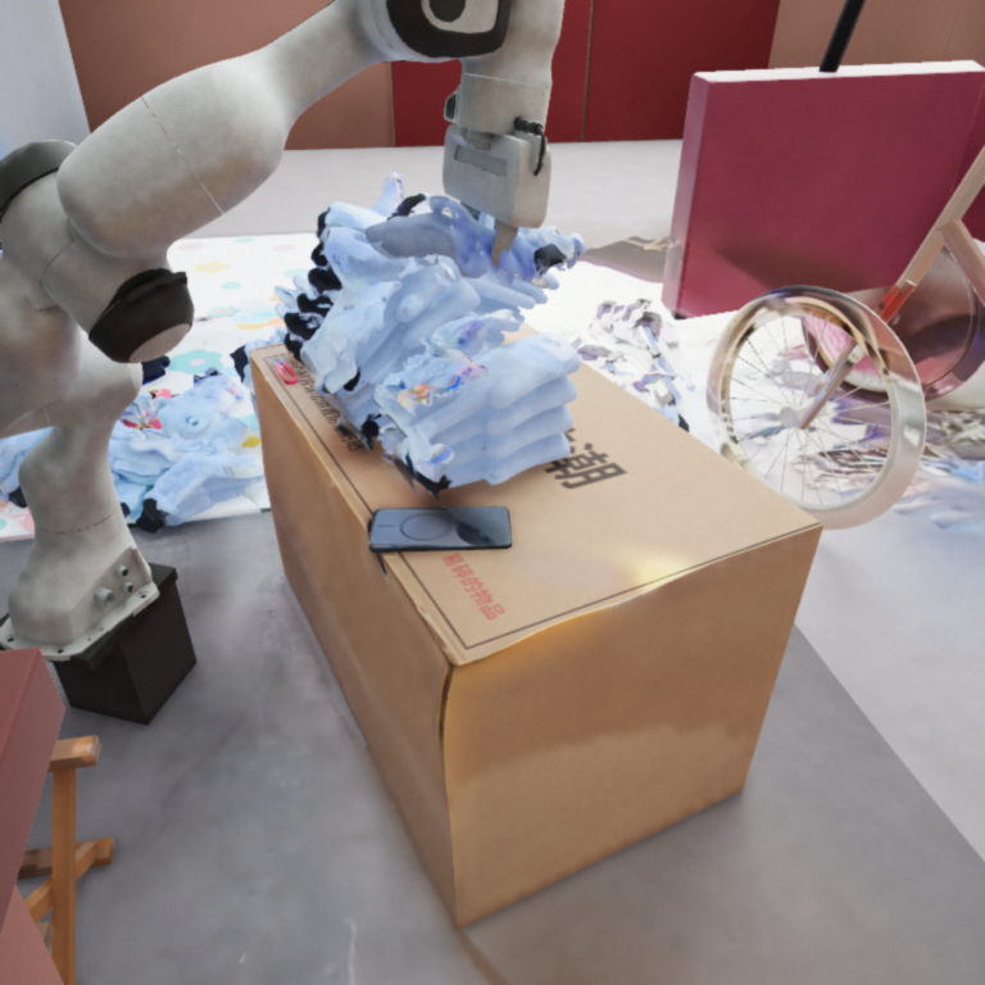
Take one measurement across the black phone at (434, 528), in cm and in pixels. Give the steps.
Real size ≈ 15.4 cm
Edges: (370, 531), (511, 526)
Size in the image = √((511 − 370)² + (531 − 526)²) = 141 px
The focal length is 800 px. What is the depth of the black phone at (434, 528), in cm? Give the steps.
Depth = focal length × real size / size in the image = 800 × 15.4 / 141 = 87.4 cm
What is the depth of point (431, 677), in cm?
77.4
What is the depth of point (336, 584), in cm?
107.9
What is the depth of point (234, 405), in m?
2.12
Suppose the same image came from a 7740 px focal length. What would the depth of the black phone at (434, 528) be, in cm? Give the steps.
Depth = focal length × real size / size in the image = 7740 × 15.4 / 141 = 845.4 cm
